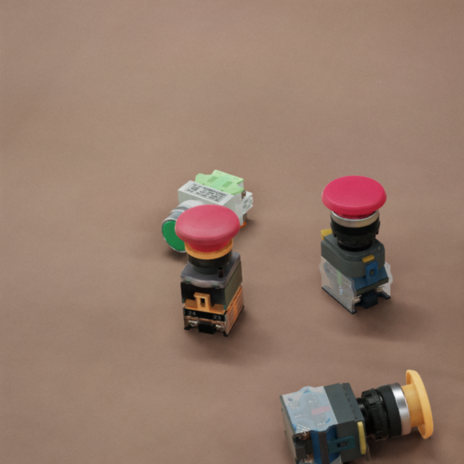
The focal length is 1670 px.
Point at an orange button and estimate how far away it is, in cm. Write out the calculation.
Pixel: (348, 422)
Opposite edges: (284, 432), (430, 408)
Size in pixels = sqrt((430 - 284)^2 + (432 - 408)^2) = 148 px
Physical size: about 8.0 cm
Distance from the camera = focal length * physical size / size in pixels = 1670 * 8.0 / 148 = 90.3 cm
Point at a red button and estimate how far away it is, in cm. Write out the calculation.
Pixel: (205, 249)
Opposite edges: (206, 204), (212, 334)
Size in pixels = sqrt((212 - 206)^2 + (334 - 204)^2) = 130 px
Physical size: about 8.2 cm
Distance from the camera = focal length * physical size / size in pixels = 1670 * 8.2 / 130 = 105.3 cm
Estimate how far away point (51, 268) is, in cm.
108.3
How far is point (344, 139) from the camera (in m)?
1.195
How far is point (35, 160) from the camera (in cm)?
119.5
